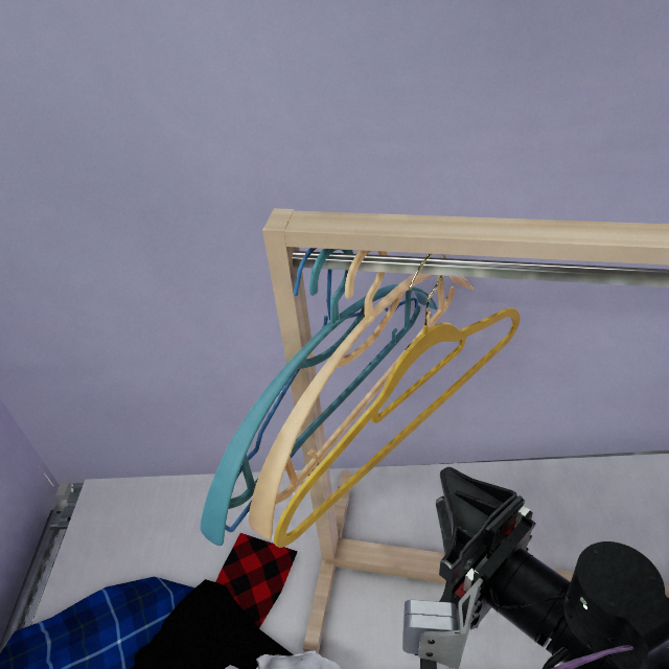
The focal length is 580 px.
- the wooden clothes rack at x=304, y=224 z distance from camera: 49.0 cm
- the teal hanger at x=222, y=494 camera depth: 50.0 cm
- foreground pick, point x=649, y=494 vs the light orange hanger at x=259, y=518: the light orange hanger at x=259, y=518
- the yellow hanger at x=444, y=336 range from camera: 58.3 cm
- larger camera distance point x=114, y=557 or point x=290, y=310: point x=114, y=557
- deeper object, point x=581, y=654 vs point x=369, y=539: point x=369, y=539
- the light orange hanger at x=259, y=518 / the wooden clothes rack at x=304, y=224 distance: 27.0 cm
